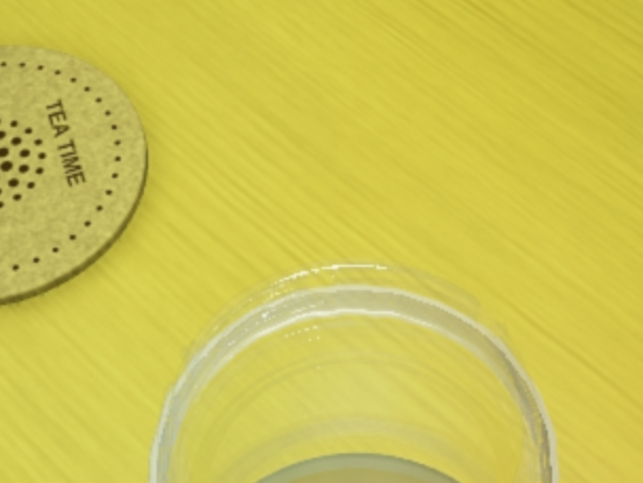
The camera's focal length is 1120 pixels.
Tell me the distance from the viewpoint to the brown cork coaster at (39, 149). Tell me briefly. Roughly 347 millimeters from the viewpoint.
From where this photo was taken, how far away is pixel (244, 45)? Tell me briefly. Depth: 373 millimeters.
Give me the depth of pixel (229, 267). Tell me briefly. 329 millimeters from the camera.
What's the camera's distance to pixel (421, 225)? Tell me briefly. 334 millimeters, roughly.
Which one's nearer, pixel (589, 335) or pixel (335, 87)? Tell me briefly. Should be pixel (589, 335).
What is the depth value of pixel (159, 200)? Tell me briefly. 342 millimeters, roughly.
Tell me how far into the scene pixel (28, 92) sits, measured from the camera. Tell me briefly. About 359 millimeters from the camera.
